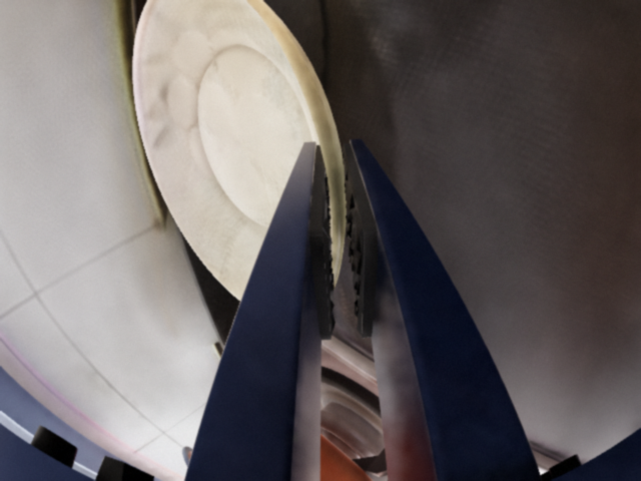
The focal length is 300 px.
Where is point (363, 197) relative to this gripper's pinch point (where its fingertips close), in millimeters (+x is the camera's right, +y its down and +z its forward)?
(3, 11, -40)

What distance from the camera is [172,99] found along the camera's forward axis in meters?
0.155

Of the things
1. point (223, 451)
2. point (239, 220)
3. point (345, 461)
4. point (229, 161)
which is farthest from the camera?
point (345, 461)

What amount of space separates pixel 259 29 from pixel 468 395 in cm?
11.4

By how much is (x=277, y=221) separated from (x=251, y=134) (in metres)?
0.101

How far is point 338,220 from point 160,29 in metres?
0.136

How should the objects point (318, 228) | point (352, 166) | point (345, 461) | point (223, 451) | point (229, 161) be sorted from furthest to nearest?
point (345, 461)
point (229, 161)
point (352, 166)
point (318, 228)
point (223, 451)

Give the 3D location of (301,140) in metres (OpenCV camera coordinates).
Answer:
(-0.007, -0.039, 0.111)

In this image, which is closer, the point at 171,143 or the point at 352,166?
the point at 352,166

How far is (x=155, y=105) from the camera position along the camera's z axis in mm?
157

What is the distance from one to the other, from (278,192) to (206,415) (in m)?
0.125

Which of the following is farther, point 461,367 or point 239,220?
point 239,220

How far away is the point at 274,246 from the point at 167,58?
0.158 m

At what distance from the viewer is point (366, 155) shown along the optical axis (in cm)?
7.0

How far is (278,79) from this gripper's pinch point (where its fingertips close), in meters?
0.050

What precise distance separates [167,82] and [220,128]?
2.00 inches

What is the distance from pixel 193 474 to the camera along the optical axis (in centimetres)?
1.5

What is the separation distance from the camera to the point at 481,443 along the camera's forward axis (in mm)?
16

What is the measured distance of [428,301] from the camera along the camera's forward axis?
29 mm

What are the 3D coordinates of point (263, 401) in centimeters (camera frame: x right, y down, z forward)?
(-0.4, 1.3, 2.1)

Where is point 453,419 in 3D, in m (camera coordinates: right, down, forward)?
(0.010, 0.013, 0.018)

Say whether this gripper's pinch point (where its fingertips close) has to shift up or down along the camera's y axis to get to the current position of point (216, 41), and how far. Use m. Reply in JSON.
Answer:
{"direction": "up", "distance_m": 0.074}

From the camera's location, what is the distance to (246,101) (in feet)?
0.399

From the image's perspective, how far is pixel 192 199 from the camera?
0.631ft

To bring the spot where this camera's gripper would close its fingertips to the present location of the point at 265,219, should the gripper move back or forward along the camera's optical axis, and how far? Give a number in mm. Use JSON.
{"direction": "forward", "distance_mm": 68}

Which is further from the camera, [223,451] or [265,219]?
[265,219]

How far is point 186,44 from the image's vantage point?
120 mm
